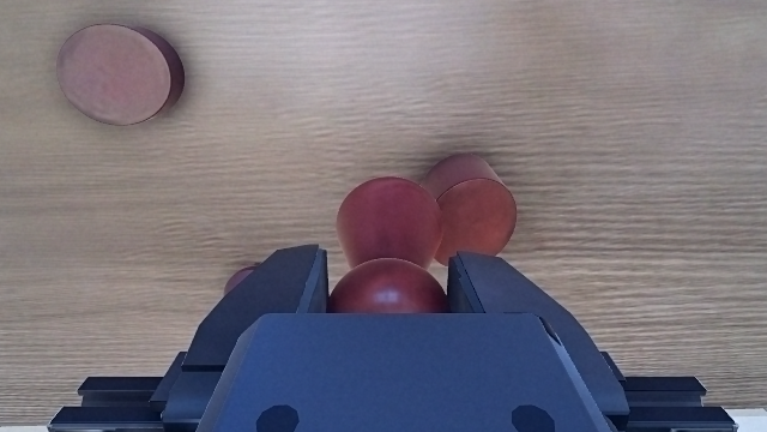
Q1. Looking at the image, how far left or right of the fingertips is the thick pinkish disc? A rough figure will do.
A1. 12 cm left

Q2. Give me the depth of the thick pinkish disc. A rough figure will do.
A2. 19 cm

